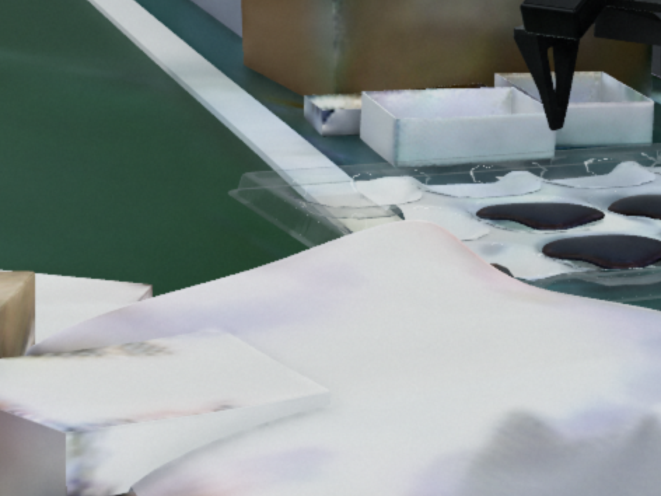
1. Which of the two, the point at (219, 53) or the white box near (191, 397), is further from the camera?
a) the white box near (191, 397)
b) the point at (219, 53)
b
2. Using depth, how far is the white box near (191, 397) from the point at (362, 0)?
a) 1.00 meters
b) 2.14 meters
a
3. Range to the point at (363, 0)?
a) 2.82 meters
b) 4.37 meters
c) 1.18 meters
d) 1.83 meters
d
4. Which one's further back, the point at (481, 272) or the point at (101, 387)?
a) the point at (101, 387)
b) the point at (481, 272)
b
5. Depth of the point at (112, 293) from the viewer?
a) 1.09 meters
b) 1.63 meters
a
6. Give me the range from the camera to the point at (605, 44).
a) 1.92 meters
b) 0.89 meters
a
